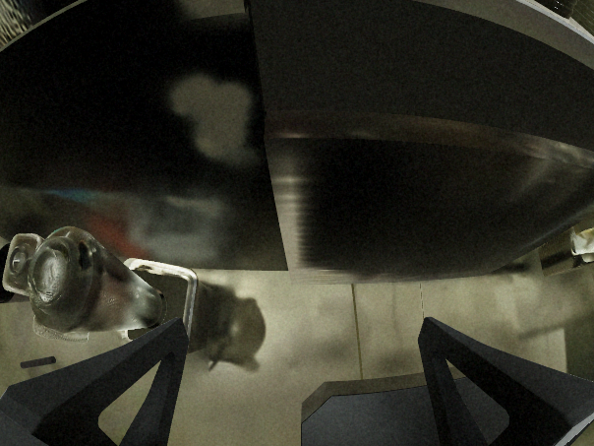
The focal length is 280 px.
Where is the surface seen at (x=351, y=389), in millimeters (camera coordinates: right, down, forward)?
(120, 369, 538)

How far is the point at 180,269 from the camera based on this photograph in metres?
0.66

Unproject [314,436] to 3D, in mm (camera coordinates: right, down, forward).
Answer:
(32, 428, 448)

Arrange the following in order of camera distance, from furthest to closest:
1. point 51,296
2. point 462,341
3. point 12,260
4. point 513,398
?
1. point 12,260
2. point 51,296
3. point 462,341
4. point 513,398

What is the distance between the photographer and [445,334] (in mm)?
83

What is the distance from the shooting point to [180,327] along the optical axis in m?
0.10

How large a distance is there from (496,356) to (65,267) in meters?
0.50

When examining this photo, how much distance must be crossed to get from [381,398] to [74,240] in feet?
2.10

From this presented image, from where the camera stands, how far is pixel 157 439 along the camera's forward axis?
0.07 m

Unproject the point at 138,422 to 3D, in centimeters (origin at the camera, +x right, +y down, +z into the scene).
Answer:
(-5.8, 7.3, 7.2)

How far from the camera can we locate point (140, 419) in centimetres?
7.3

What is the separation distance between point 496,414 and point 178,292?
2.756 ft

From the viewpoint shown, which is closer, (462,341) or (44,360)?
(462,341)

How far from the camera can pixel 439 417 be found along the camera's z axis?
0.08m

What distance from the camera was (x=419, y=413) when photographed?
1.493ft

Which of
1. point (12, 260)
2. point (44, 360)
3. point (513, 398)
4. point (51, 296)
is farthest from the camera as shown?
point (44, 360)

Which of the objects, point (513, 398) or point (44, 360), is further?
point (44, 360)

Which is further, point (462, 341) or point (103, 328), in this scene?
point (103, 328)

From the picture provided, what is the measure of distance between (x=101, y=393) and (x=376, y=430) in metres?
0.59

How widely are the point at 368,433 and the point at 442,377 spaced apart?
52.4cm

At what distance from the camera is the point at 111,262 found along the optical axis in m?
0.41

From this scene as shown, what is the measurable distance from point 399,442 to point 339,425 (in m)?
0.14

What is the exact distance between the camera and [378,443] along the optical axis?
0.43 metres
